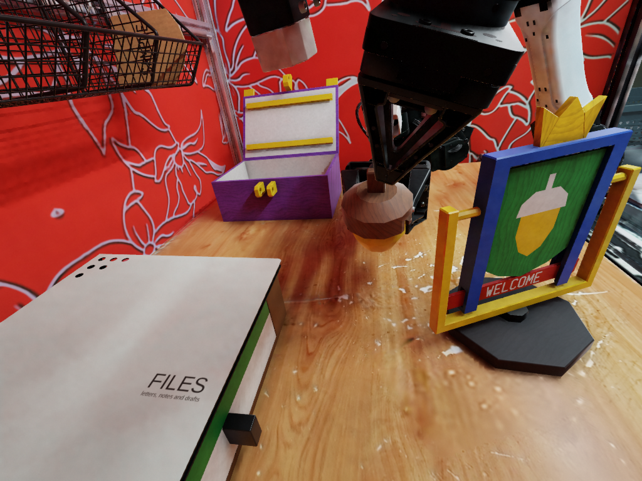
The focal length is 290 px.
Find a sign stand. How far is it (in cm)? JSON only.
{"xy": [543, 335], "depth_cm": 28.0}
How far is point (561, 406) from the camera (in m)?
0.237
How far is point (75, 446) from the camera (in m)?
0.169
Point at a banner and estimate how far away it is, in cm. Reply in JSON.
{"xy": [494, 288], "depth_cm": 28.5}
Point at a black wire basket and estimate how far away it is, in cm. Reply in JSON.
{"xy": [56, 91], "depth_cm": 30.2}
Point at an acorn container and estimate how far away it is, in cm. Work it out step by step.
Position in the image: (367, 219)
Endpoints: (346, 191), (405, 223)
Apparent span = √((405 - 346)² + (223 - 191)²) = 67 px
Real span ≈ 6.6 cm
Distance from the camera = focal length · real span / apparent span = 290 · 6.6 / 67 = 28.6 cm
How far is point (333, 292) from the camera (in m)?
0.394
